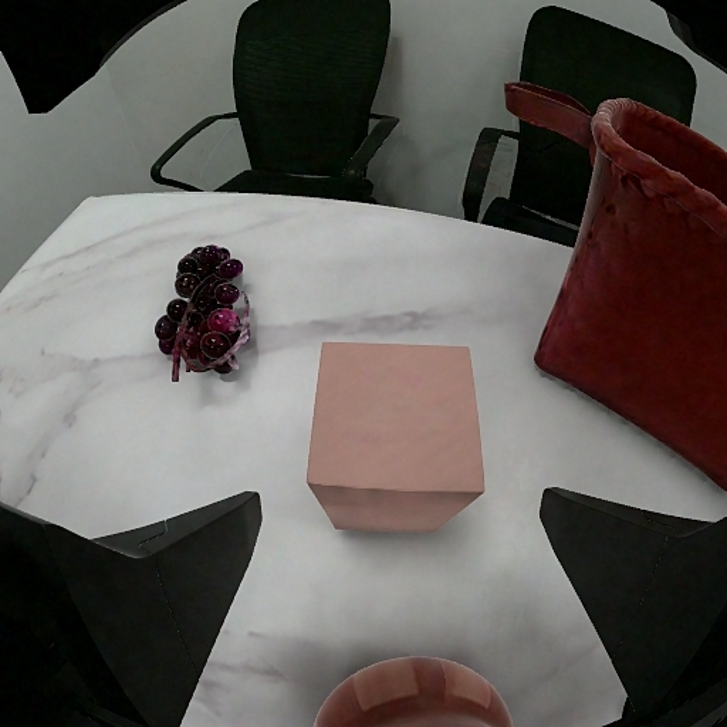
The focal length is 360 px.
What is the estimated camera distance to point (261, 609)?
17.0 cm

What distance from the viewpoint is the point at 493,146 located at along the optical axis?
2.083ft

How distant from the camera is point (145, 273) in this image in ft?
1.10

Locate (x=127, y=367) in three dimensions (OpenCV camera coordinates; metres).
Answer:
(-0.202, 0.003, 0.267)

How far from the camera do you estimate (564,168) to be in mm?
689

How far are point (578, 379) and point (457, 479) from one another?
6.91 inches

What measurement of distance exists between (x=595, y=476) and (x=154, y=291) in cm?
41.3

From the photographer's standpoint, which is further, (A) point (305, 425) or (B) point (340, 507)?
(A) point (305, 425)

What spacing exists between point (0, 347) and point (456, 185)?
3.808ft

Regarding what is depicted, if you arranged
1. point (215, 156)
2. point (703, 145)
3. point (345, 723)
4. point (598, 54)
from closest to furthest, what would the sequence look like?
point (345, 723), point (703, 145), point (598, 54), point (215, 156)

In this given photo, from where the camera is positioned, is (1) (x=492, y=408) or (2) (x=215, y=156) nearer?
(1) (x=492, y=408)

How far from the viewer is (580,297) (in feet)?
0.62

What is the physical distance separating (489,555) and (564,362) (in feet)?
0.46

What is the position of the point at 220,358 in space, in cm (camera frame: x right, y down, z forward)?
(-9.5, -0.3, 23.0)

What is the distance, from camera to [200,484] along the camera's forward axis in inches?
8.38

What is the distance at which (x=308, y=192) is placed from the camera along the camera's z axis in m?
0.94

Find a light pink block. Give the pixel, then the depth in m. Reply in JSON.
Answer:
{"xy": [374, 418], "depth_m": 0.126}

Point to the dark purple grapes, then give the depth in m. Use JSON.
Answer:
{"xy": [212, 297], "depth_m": 0.285}

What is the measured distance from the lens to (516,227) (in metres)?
0.84
